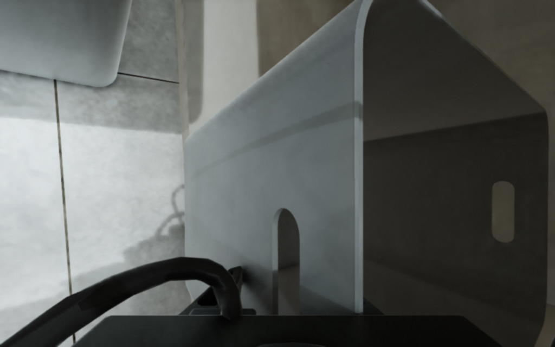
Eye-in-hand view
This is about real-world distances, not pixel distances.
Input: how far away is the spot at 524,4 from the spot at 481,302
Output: Close to 45.0 centimeters.
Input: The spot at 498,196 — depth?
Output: It's roughly 38.9 centimeters from the lens.
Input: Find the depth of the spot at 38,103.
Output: I'd estimate 26.6 centimeters.
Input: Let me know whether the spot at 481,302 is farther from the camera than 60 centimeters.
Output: no
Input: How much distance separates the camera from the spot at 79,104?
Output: It's roughly 28.7 centimeters from the lens.
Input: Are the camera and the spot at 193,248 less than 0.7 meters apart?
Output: yes
